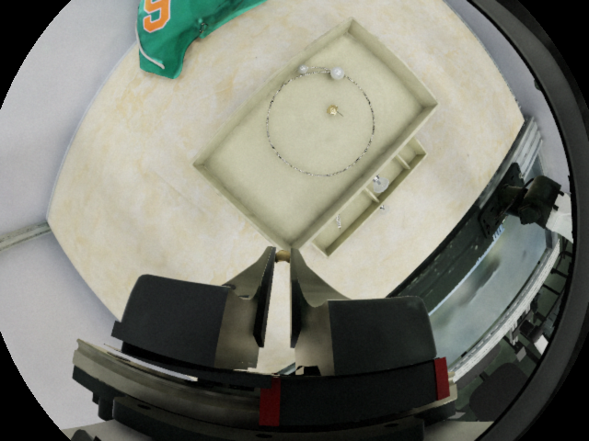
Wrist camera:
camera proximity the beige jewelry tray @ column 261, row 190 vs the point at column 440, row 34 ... beige jewelry tray @ column 261, row 190
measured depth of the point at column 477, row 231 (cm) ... 34.4
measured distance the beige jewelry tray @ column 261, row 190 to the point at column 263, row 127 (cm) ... 6.4
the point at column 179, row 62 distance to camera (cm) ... 25.3
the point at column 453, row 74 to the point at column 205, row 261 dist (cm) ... 58.4
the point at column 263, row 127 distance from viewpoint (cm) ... 19.8
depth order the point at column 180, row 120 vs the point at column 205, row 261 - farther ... point at column 205, row 261
